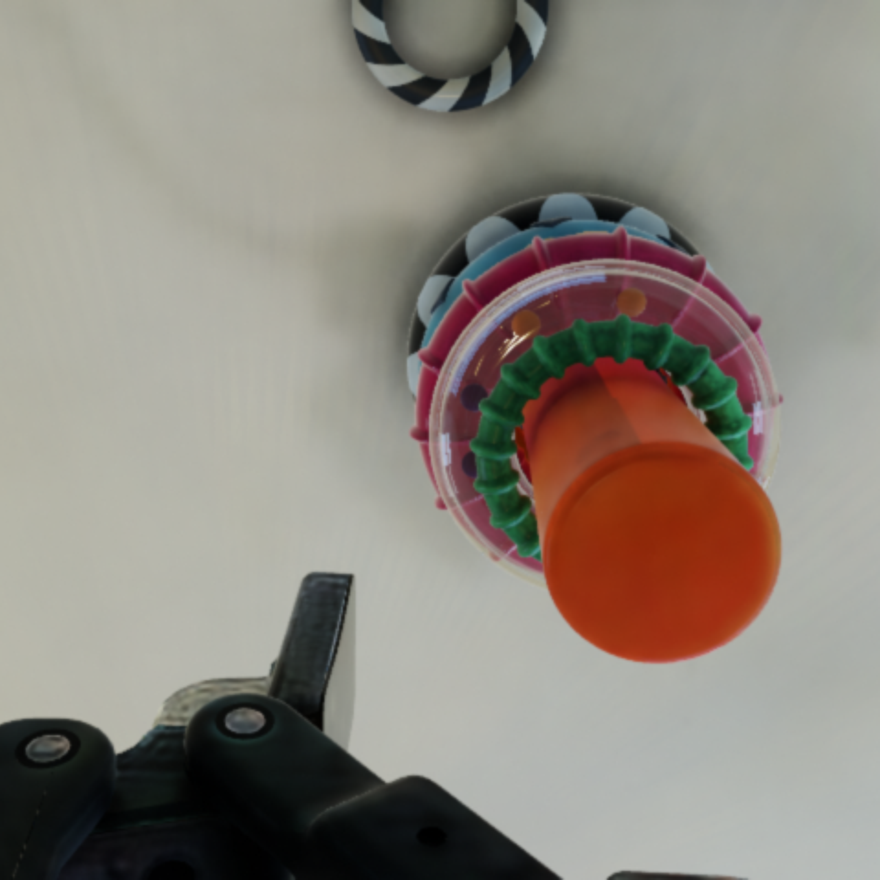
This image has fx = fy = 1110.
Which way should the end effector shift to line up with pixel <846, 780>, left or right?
My answer: right.
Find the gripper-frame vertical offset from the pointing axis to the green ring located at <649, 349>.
Just 22 mm up.
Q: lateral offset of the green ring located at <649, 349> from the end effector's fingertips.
I'd say 13 mm right.
